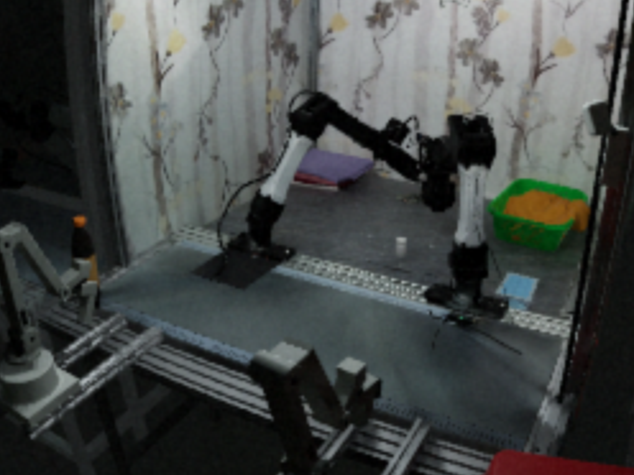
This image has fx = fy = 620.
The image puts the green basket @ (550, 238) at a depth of 1.72 meters.
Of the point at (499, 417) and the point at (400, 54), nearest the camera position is the point at (499, 417).
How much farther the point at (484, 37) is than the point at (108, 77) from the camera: 0.45 meters.
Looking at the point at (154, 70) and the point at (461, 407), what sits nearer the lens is the point at (461, 407).
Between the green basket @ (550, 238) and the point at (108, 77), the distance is 1.31 meters.
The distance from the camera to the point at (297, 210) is 2.05 meters.
